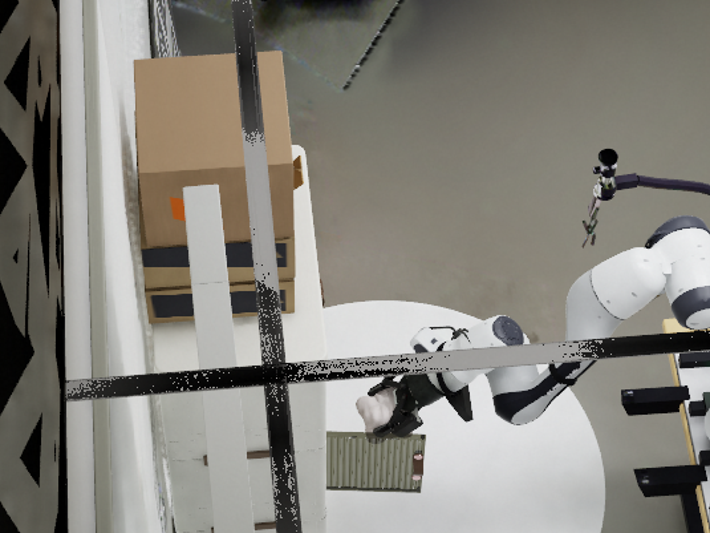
the surface at column 296, row 271/the surface at column 97, row 164 closer to camera: The surface at column 97, row 164
range to the brown cardboard box at column 158, row 311: 3.3 m
estimated depth of the surface at column 698, row 419: 4.1 m
the surface at column 296, row 271 / the white cloth at column 370, row 414 distance: 0.4 m
